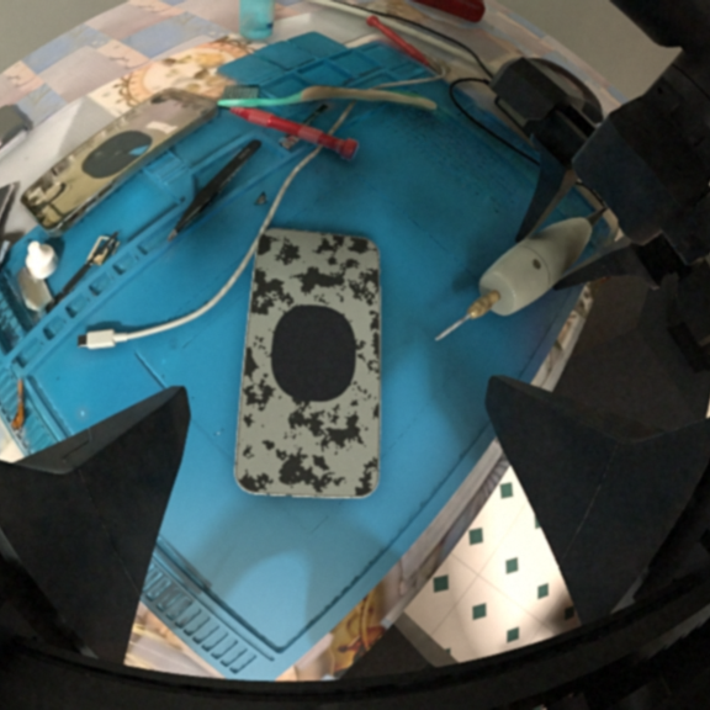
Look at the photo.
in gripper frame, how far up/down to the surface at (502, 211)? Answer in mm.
54mm up

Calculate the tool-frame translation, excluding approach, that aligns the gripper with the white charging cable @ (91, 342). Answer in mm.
125mm to the left, 13mm down

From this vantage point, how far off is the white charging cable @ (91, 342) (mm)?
189mm

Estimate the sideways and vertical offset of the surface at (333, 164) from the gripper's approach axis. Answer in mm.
12mm to the right, 79mm up

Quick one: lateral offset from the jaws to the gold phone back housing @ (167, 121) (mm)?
110mm to the left

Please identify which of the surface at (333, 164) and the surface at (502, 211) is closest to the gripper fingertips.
the surface at (333, 164)

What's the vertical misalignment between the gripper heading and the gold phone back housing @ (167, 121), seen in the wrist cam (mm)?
120mm up

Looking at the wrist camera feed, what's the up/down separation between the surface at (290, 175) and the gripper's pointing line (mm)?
70mm up

